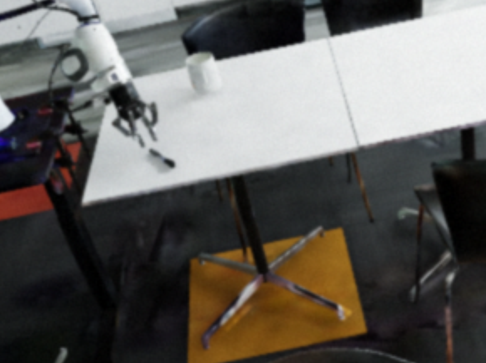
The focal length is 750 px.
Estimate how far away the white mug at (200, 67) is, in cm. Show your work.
Actual size: about 13.9 cm
Edges: (196, 53), (209, 93)
Size in the image = sqrt((209 - 196)^2 + (93 - 53)^2) = 42 px
Distance from the camera = focal length * actual size / size in the image = 750 * 13.9 / 42 = 248.2 cm
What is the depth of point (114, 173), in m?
2.117
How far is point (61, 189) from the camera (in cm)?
228.9
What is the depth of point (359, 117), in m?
2.117
